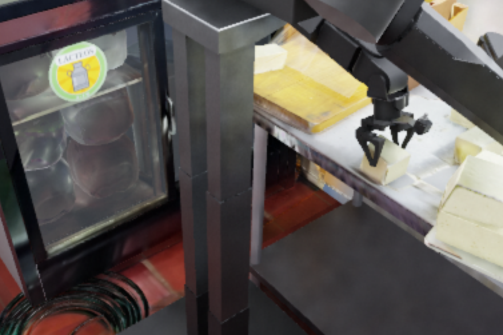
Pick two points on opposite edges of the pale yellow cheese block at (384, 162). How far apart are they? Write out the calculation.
True span ≈ 8.8 cm
Edges: (374, 178), (396, 145)
Span in pixels = sqrt((396 - 374)^2 + (178 - 145)^2) = 40 px
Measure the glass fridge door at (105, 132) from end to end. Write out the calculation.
True span ≈ 56.4 cm
Edges: (6, 161), (174, 113)
Span in pixels = sqrt((174 - 6)^2 + (161 - 113)^2) = 175 px
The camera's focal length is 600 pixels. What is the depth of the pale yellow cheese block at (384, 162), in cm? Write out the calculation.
Depth = focal length * true span / span in pixels = 600 * 8.8 / 40 = 132.0 cm
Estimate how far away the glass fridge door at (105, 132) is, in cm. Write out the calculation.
Depth = focal length * true span / span in pixels = 600 * 56.4 / 175 = 193.4 cm
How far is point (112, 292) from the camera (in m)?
2.140
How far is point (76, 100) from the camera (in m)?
1.752
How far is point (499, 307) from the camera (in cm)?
190.7
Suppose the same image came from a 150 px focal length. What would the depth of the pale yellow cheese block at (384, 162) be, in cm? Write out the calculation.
Depth = focal length * true span / span in pixels = 150 * 8.8 / 40 = 33.0 cm
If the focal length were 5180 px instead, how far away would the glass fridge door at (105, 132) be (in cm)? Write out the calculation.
Depth = focal length * true span / span in pixels = 5180 * 56.4 / 175 = 1669.4 cm
